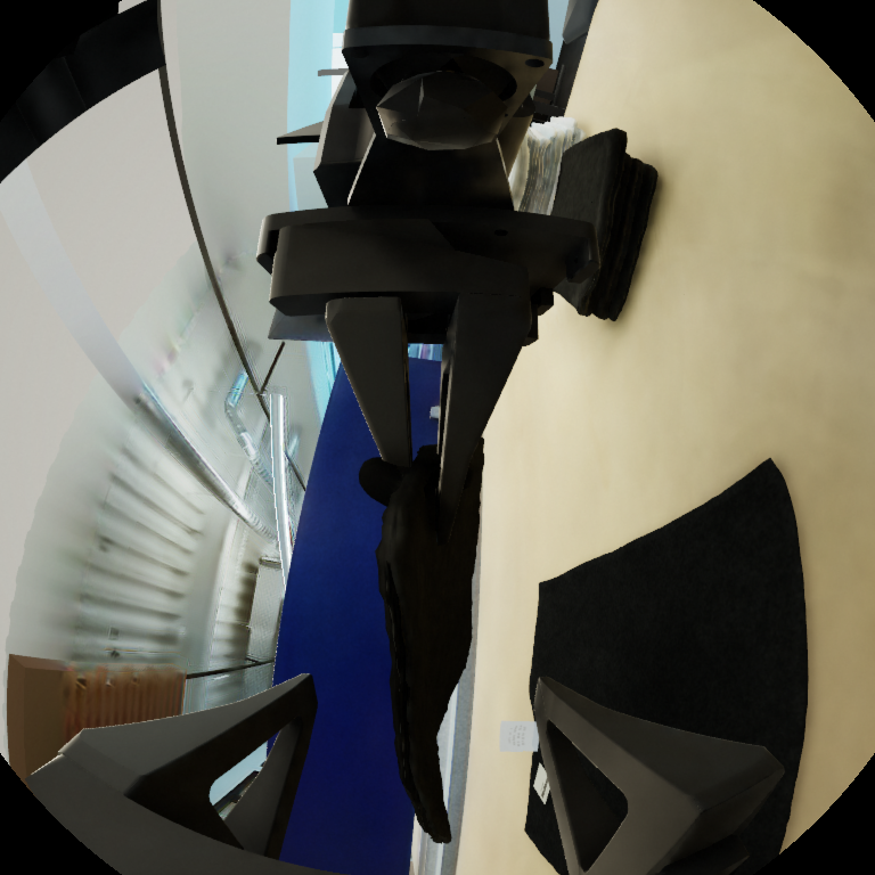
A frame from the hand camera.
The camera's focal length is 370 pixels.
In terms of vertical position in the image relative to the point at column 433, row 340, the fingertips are further down.
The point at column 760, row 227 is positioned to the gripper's right.
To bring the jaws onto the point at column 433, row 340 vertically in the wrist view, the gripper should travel 4.6 in up.
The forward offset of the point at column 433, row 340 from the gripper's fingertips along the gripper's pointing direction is 2.3 in.
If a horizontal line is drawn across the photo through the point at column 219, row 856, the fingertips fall above it.
